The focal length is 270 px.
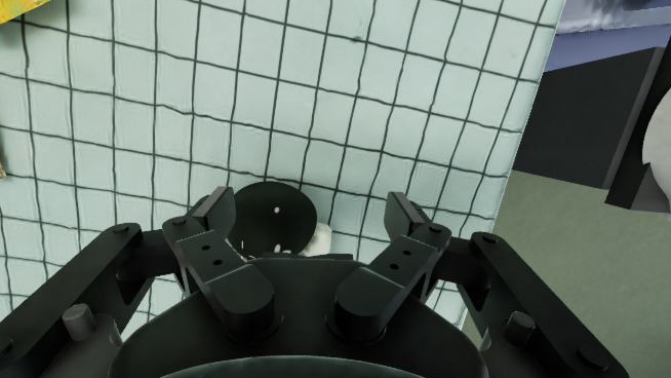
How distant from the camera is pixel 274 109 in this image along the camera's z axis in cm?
25.4

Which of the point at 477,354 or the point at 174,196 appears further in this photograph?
the point at 174,196

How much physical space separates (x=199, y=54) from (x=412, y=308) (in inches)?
10.44

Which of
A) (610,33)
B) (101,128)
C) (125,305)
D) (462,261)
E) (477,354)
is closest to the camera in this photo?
(477,354)

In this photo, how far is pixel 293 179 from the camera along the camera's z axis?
0.891 ft

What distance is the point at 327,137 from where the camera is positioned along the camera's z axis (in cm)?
26.5

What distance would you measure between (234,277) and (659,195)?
0.42 metres

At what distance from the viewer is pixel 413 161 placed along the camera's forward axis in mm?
279

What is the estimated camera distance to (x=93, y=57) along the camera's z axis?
0.752 ft

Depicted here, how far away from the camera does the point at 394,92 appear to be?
0.26 meters

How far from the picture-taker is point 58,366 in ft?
0.18

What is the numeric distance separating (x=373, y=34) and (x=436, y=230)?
0.21 meters

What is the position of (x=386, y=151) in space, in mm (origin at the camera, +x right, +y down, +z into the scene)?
(50, -36, 273)

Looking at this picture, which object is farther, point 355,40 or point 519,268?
point 355,40

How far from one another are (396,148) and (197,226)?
21.6cm

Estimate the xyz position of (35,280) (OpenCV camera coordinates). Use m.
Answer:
(-0.329, 0.101, 0.268)

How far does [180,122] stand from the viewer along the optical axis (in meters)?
0.25

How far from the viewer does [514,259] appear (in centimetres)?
9.3

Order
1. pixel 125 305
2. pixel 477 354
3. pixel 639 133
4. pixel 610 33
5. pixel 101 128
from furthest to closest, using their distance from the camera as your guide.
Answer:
pixel 610 33 > pixel 639 133 > pixel 101 128 > pixel 125 305 > pixel 477 354

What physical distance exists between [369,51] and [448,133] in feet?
0.36

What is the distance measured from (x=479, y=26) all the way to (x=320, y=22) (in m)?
0.14

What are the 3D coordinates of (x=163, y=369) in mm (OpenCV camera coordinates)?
(-35, 36, 50)
